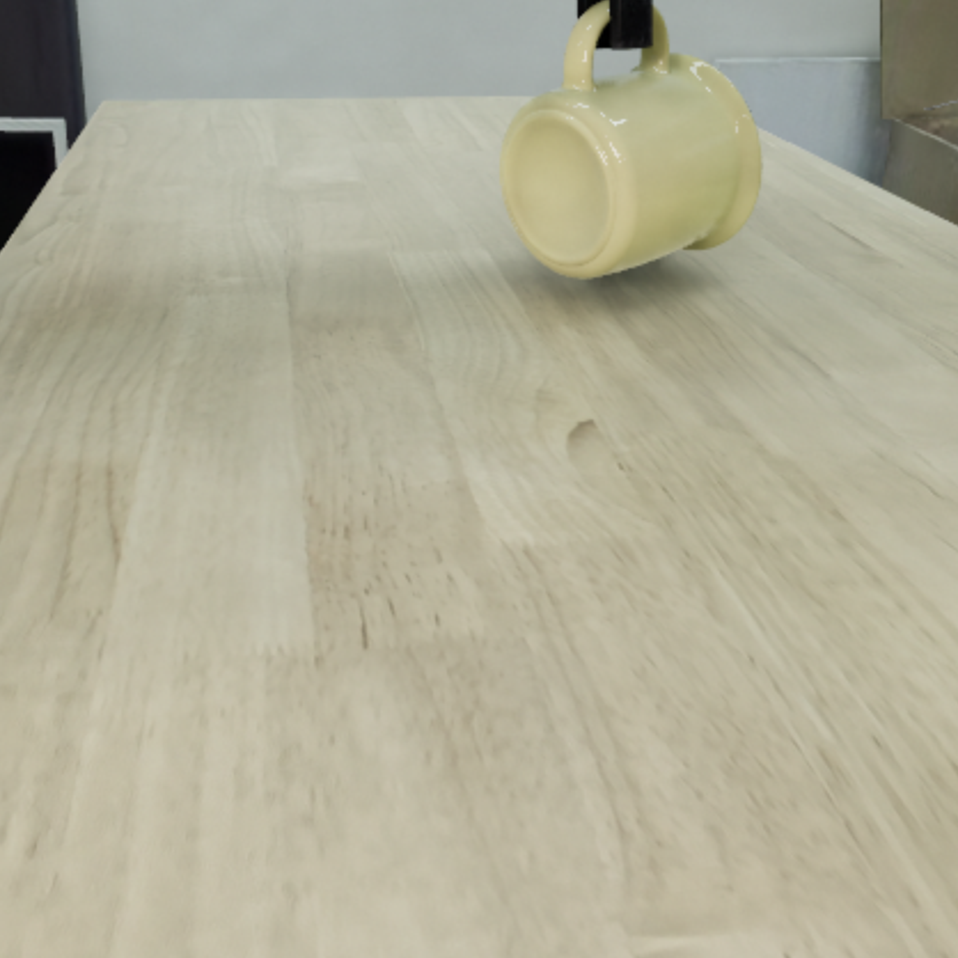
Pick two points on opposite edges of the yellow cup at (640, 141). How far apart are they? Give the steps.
Physical span ≈ 11.9 cm
Edges: (532, 251), (714, 68)
Apparent span = sqrt((714 - 532)^2 + (251 - 68)^2) = 258 px
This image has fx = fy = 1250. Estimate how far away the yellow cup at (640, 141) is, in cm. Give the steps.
Depth = focal length * physical span / apparent span = 1250 * 11.9 / 258 = 57.7 cm
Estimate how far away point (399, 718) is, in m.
0.28
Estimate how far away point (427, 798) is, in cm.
25.6
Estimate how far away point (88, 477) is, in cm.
38.9
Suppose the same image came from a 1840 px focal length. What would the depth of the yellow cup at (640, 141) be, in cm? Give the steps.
Depth = focal length * physical span / apparent span = 1840 * 11.9 / 258 = 84.9 cm
